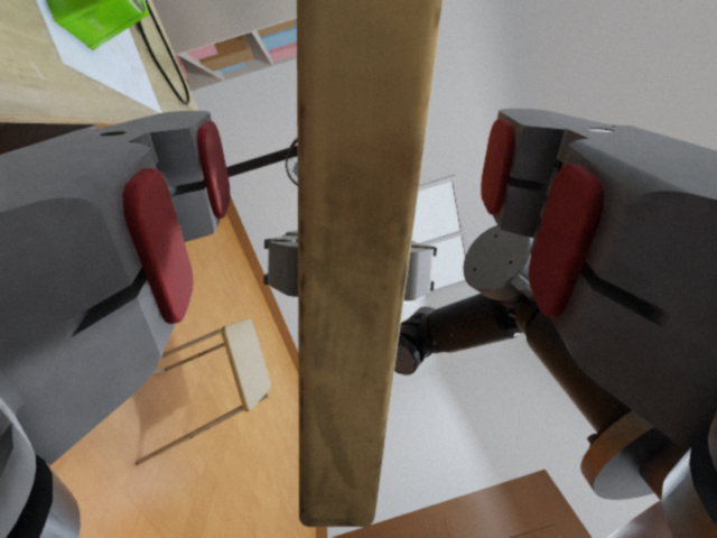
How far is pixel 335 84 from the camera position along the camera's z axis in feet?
0.415

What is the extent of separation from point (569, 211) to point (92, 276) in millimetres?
84

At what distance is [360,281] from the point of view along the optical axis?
0.515 ft

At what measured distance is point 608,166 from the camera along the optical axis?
62 mm

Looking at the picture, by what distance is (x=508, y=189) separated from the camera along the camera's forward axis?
114 mm

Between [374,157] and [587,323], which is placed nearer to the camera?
[587,323]

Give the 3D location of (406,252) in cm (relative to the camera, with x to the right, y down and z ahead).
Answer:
(2.1, -0.7, 15.5)

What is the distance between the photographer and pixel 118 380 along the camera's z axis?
0.060 metres

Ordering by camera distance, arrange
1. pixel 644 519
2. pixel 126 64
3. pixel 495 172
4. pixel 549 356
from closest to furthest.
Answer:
pixel 495 172
pixel 644 519
pixel 549 356
pixel 126 64

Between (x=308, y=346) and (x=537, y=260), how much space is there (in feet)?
0.383

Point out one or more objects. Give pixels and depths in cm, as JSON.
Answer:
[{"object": "stool", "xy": [235, 334], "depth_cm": 140.7}, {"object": "white paper sheet", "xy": [119, 67], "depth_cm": 48.9}]

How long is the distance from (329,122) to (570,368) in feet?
1.080

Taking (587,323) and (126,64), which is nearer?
(587,323)

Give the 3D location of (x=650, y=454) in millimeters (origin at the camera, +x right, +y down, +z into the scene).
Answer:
(224, 143, 265)

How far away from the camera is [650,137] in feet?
0.261

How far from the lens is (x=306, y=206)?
0.144 metres

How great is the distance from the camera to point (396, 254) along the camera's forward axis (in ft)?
0.502

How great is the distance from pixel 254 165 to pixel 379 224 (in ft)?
4.834
